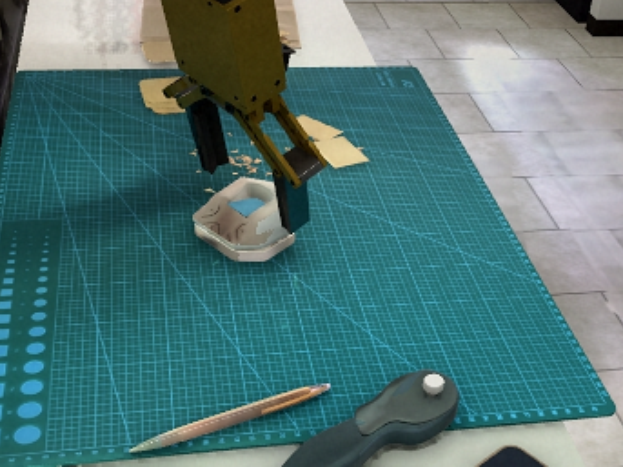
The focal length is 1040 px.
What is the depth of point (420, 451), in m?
0.691
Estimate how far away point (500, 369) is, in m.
0.765
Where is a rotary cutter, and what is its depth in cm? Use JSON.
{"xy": [416, 420], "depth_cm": 68.3}
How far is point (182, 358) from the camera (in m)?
0.746
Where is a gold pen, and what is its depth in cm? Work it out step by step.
Position in the image: (240, 417)
Edges: (129, 452), (329, 385)
Apparent size = sqrt((329 - 129)^2 + (452 - 385)^2) = 211 px
True size ≈ 14.2 cm
Depth = focal length * true size / apparent size = 1040 * 14.2 / 211 = 70.0 cm
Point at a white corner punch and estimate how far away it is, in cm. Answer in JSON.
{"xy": [251, 204], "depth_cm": 88.0}
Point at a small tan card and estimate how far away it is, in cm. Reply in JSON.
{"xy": [338, 157], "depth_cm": 101.8}
